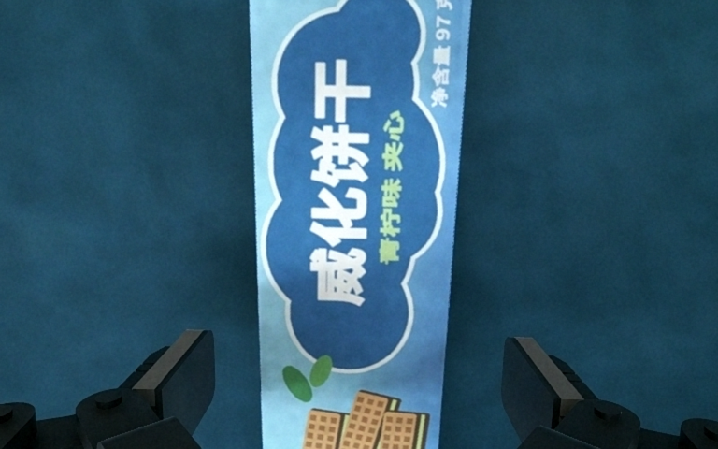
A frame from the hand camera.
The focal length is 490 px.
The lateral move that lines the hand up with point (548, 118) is 66 mm to the right.
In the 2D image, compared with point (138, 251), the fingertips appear lower.
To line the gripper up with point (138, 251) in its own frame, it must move 25 mm up.
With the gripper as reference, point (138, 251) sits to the left.
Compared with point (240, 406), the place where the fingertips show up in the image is higher.
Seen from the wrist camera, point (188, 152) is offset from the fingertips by 60 mm to the left.
